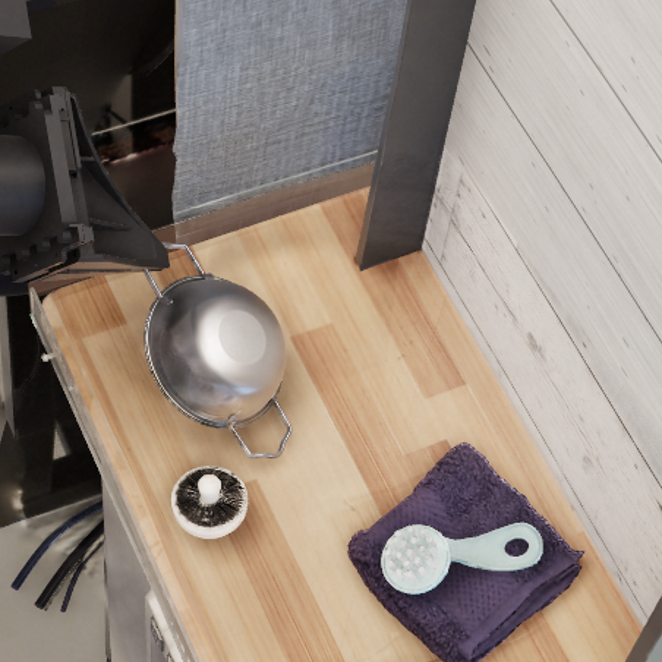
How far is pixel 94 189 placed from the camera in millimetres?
1090

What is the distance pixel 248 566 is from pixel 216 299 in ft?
0.52

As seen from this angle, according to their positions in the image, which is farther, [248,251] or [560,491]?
[248,251]

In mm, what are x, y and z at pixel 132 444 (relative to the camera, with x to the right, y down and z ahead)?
(-121, 69, 1132)

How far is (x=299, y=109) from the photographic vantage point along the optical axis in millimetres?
1184

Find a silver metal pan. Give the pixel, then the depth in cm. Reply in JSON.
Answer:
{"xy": [224, 337], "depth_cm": 110.2}

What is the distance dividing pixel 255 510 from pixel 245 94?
25.6 cm

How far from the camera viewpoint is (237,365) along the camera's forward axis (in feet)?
3.62

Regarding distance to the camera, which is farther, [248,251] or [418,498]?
[248,251]

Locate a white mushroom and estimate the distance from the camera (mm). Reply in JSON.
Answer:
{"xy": [199, 514], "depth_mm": 1084}

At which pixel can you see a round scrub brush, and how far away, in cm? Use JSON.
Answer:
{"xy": [407, 558], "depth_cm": 108.2}

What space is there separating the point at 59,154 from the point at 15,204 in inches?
1.50

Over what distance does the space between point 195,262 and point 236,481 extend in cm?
13.9

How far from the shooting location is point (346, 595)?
1089 millimetres

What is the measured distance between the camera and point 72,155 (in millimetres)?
1052

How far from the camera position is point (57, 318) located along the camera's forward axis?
1.18 metres

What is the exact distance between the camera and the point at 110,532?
1.34 metres

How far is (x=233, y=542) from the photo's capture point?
1102mm

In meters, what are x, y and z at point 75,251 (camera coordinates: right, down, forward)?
(-0.145, -0.045, 1.055)
